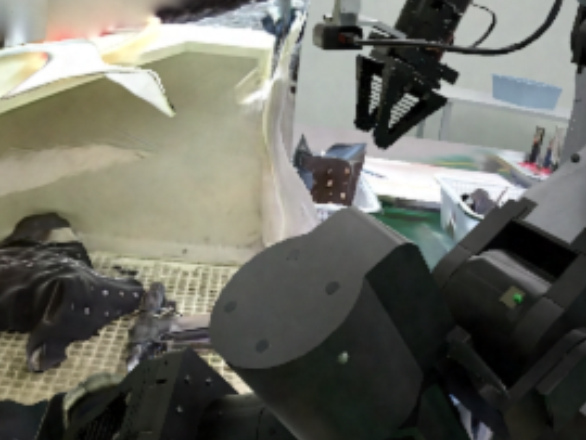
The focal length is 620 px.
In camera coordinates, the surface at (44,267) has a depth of 65.2 centimeters.
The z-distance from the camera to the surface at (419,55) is 55.2 centimeters.
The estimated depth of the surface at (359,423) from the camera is 19.9 centimeters.
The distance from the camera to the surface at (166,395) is 26.2 centimeters.
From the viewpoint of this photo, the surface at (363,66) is 62.8 centimeters away.
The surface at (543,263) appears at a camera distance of 27.2 centimeters.
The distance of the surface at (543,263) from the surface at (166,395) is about 18.2 centimeters.
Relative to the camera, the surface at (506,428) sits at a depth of 22.4 centimeters.
